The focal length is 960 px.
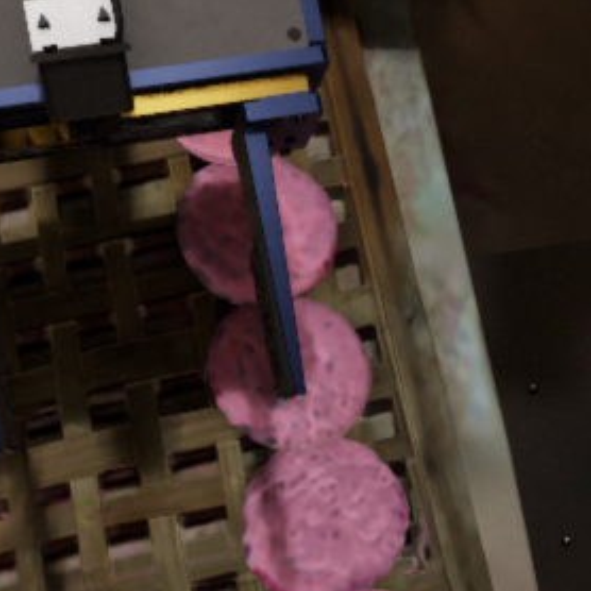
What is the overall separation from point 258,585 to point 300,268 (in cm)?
16.0

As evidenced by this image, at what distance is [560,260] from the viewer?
1.151m

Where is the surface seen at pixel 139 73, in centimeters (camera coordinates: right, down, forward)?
(-4.8, -6.7, 30.3)

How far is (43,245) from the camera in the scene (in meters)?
0.492

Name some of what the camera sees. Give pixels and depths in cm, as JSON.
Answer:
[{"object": "pink disc", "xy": [330, 513], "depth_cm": 45.8}]

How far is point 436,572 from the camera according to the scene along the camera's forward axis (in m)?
0.458

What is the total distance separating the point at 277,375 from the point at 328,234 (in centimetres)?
19.5

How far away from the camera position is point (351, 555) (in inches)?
17.79

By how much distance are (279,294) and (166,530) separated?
0.192m

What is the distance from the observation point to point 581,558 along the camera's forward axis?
104.6 cm

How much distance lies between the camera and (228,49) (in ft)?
1.013

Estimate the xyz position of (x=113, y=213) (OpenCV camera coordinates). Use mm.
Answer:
(-94, -41, 503)

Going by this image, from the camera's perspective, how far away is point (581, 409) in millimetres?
1099

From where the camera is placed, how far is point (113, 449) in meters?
0.461

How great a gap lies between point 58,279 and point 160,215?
6.2cm
